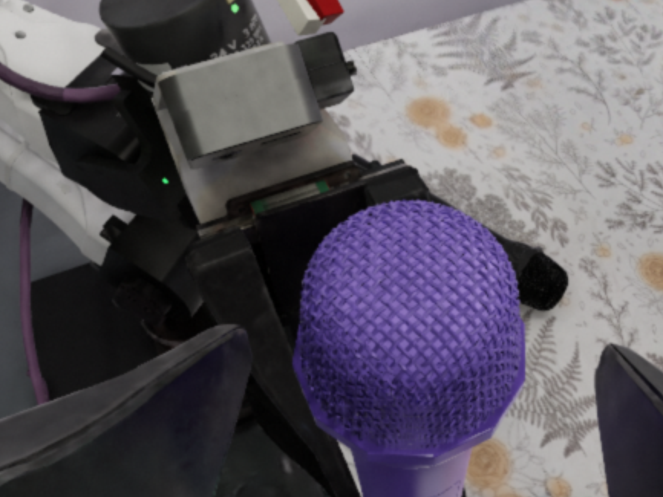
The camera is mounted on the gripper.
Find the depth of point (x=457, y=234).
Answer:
0.135 m
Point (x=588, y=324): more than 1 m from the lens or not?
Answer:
no
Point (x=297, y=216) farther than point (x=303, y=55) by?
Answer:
0.034 m
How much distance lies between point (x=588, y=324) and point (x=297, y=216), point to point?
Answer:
0.413 m
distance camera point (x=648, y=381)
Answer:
0.111 m
